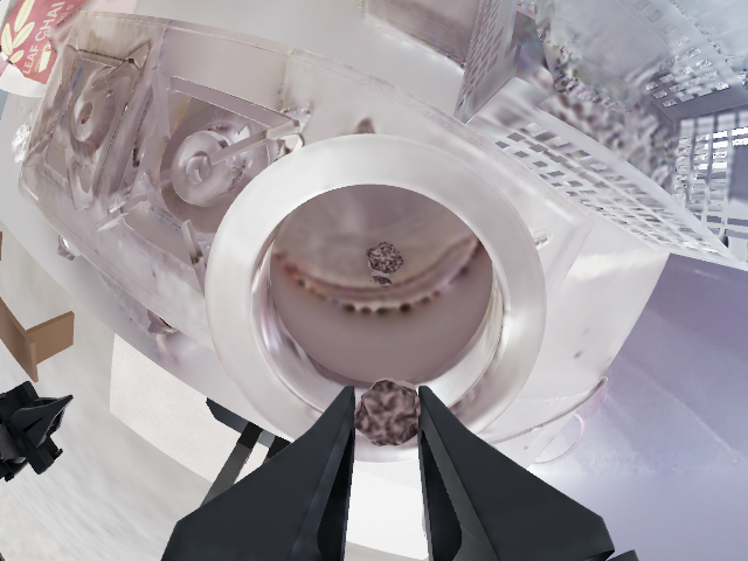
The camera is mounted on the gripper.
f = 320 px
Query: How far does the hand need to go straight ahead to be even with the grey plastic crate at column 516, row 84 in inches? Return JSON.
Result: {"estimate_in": 5.0}
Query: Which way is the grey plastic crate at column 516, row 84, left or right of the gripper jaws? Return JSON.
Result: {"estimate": "right"}
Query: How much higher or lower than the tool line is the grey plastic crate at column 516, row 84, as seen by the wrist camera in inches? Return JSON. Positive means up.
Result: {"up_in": 5.2}
